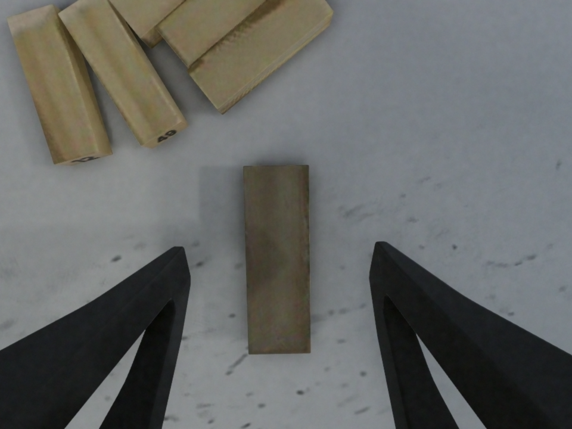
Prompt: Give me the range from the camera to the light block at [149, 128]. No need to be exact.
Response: From the lens, the light block at [149, 128] is about 12 centimetres away.

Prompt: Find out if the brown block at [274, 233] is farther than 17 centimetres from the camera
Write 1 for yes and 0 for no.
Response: 0

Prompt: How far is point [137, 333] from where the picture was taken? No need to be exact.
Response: Point [137, 333] sits 7 centimetres from the camera.

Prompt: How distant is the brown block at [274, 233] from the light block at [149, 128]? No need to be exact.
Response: distance from the light block at [149, 128] to the brown block at [274, 233] is roughly 6 centimetres

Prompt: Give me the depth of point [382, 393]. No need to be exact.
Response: The depth of point [382, 393] is 14 centimetres.

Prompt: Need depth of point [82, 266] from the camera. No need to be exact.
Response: Measured from the camera, point [82, 266] is 13 centimetres away.

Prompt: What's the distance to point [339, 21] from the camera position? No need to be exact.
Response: The z-distance from the camera to point [339, 21] is 12 centimetres.

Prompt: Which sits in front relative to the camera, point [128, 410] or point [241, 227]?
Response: Of the two, point [128, 410] and point [241, 227], the one nearest the camera is point [128, 410].

